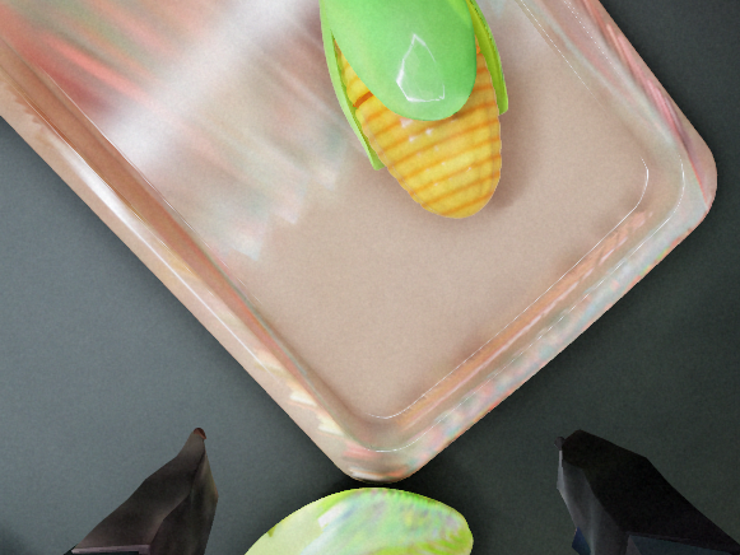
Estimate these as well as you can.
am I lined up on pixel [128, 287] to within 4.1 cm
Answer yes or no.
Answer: No.
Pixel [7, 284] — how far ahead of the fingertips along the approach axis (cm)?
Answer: Roughly 9.5 cm.
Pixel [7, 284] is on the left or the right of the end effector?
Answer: Pixel [7, 284]? left.
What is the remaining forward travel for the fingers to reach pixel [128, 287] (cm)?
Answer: Roughly 9.7 cm.
